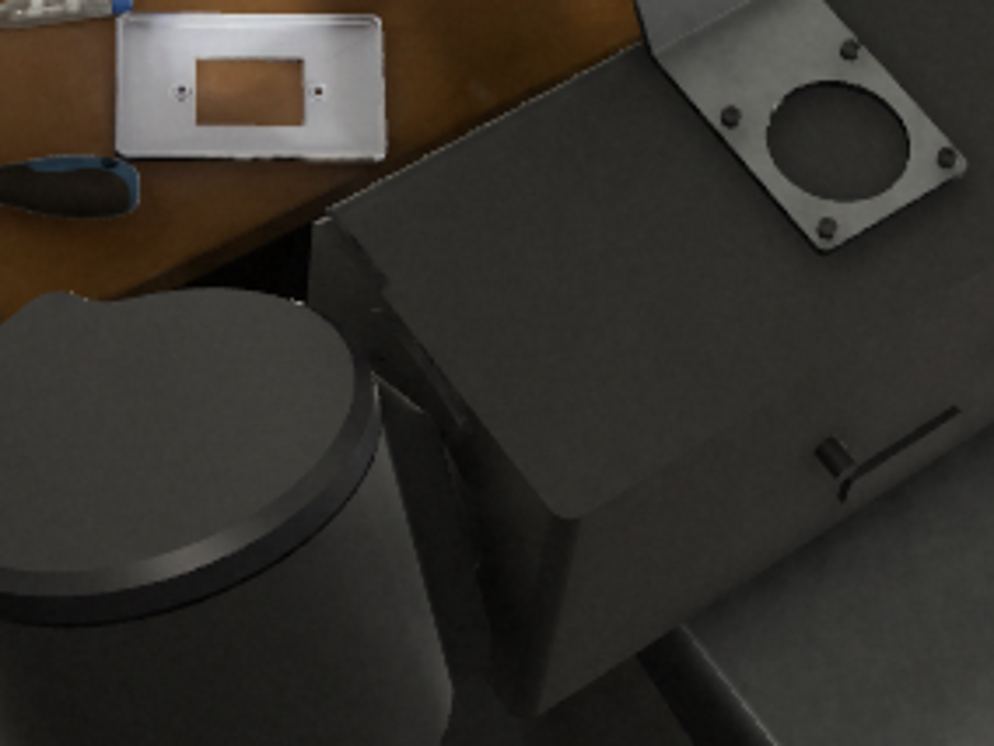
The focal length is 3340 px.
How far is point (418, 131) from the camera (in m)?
1.50
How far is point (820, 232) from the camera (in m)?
0.89
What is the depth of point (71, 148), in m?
1.47
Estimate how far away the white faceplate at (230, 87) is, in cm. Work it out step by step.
Real size ≈ 11.9 cm
Edge pixels: (116, 87), (384, 87)
Apparent size = 384 - 116 = 268 px
Depth = focal length · real size / apparent size = 3340 · 11.9 / 268 = 148.3 cm
